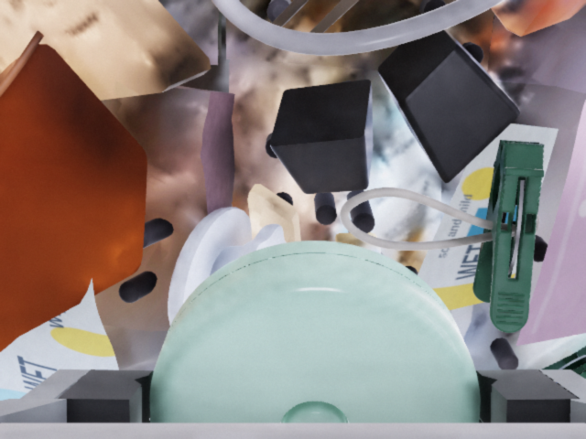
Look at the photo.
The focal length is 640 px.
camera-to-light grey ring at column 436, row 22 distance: 0.146 m.
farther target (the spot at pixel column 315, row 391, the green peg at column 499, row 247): The green peg at column 499, row 247.
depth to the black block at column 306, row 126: 0.175 m.
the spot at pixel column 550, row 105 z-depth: 0.204 m.
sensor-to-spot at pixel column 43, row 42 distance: 0.169 m.
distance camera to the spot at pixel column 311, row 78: 0.201 m.
